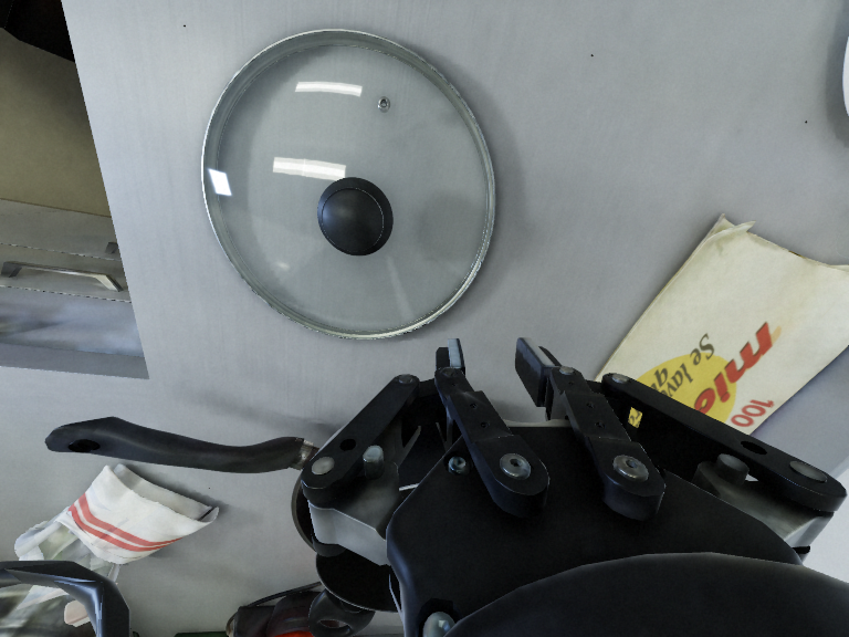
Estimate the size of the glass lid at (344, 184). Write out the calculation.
Actual size ≈ 24.1 cm
Endpoints: (202, 184), (494, 184)
Size in pixels = 494 − 202 = 292 px
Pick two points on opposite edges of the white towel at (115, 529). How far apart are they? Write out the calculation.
Actual size ≈ 11.4 cm
Endpoints: (90, 486), (134, 560)
Size in pixels = √((134 − 90)² + (560 − 486)²) = 86 px
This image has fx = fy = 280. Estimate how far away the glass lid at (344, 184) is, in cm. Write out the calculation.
Distance = focal length × actual size ÷ size in pixels = 280 × 24.1 ÷ 292 = 23.1 cm
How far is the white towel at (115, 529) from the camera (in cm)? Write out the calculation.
Distance = focal length × actual size ÷ size in pixels = 280 × 11.4 ÷ 86 = 37.1 cm
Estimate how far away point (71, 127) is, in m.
0.920
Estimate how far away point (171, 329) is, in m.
0.284
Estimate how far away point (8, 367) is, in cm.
28.5
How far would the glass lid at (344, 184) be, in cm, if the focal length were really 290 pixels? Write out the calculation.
Distance = focal length × actual size ÷ size in pixels = 290 × 24.1 ÷ 292 = 23.9 cm
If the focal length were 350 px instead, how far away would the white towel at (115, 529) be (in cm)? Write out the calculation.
Distance = focal length × actual size ÷ size in pixels = 350 × 11.4 ÷ 86 = 46.4 cm
